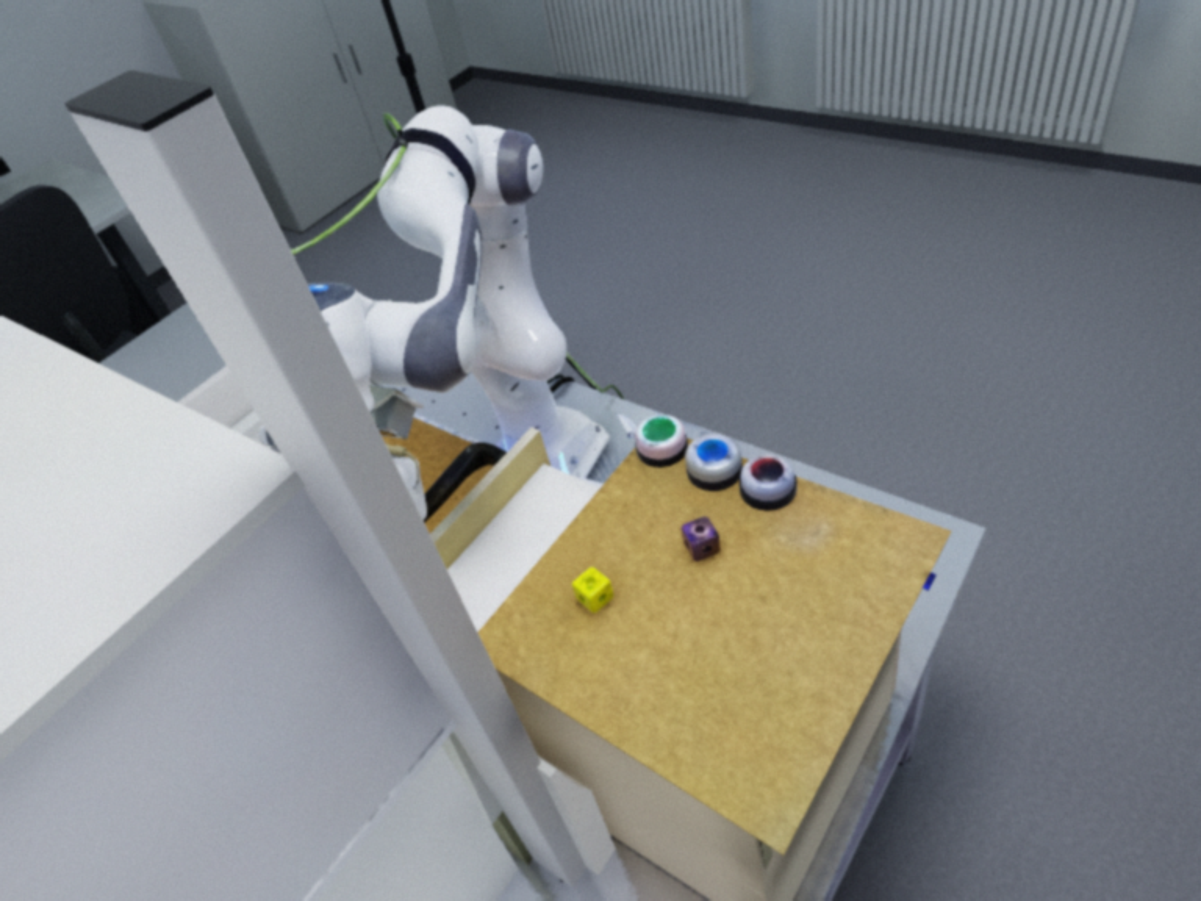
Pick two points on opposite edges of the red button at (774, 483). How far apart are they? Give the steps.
Physical size ≈ 6.9 cm
Opposite edges: (740, 483), (797, 483)
Size in the image = 797 - 740 = 57 px
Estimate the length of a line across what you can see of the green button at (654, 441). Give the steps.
Physical size ≈ 7.0 cm
Opposite edges: (634, 441), (687, 441)
Size in the image = 687 - 634 = 53 px
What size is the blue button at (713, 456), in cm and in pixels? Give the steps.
Physical size ≈ 7.5 cm
Opposite edges: (713, 433), (713, 490)
Size in the image = 490 - 433 = 57 px
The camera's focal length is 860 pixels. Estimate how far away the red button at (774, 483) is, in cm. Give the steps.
Distance from the camera = focal length · physical size / size in the image = 860 · 6.9 / 57 = 104.1 cm
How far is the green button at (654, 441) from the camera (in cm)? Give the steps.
Distance from the camera = focal length · physical size / size in the image = 860 · 7.0 / 53 = 113.6 cm
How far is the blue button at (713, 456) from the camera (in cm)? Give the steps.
Distance from the camera = focal length · physical size / size in the image = 860 · 7.5 / 57 = 113.2 cm
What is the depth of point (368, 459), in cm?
60.2
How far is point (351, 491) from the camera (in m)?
0.600
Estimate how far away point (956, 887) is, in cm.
183.3
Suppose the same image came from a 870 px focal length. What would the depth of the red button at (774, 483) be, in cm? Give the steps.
Distance from the camera = focal length · physical size / size in the image = 870 · 6.9 / 57 = 105.3 cm
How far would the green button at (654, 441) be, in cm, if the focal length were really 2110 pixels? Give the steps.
Distance from the camera = focal length · physical size / size in the image = 2110 · 7.0 / 53 = 278.7 cm
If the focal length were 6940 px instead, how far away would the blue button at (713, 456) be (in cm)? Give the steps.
Distance from the camera = focal length · physical size / size in the image = 6940 · 7.5 / 57 = 913.2 cm
